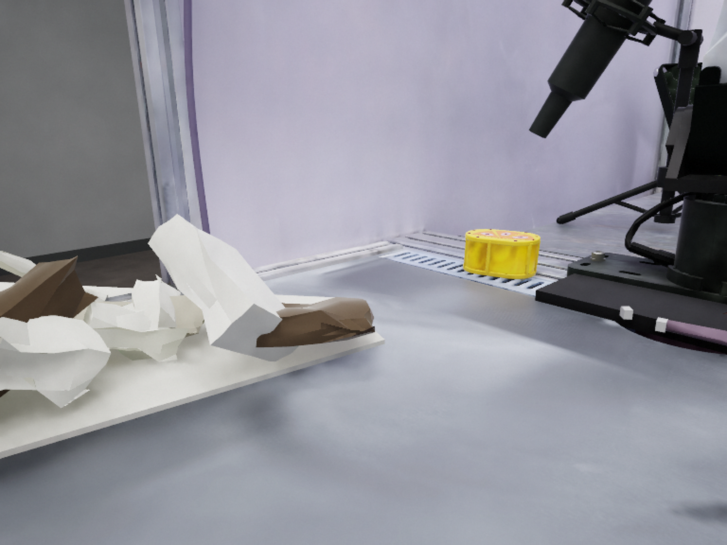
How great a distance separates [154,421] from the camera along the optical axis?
22.2 cm

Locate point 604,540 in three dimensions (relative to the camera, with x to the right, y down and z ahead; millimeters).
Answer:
(74, 82, 154)

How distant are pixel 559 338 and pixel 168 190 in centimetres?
30.1

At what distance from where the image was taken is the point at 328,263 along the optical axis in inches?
18.13

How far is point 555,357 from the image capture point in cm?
27.5

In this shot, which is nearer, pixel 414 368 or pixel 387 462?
pixel 387 462

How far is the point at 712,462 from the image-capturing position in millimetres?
189

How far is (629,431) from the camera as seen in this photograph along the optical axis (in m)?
0.208

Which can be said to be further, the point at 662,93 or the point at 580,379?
the point at 662,93

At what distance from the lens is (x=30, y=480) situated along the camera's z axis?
18.6 cm

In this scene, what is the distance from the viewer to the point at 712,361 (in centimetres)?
26.6

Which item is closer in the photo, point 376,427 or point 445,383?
point 376,427

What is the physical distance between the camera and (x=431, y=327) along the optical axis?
1.041 ft

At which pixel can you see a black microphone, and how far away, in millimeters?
(600,22), 535 millimeters

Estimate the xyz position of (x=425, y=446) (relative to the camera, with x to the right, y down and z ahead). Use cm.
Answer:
(2.5, 6.9, 20.1)

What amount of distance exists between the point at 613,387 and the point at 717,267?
0.150 meters

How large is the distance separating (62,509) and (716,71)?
0.409 m

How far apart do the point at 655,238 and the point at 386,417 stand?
1.514 ft
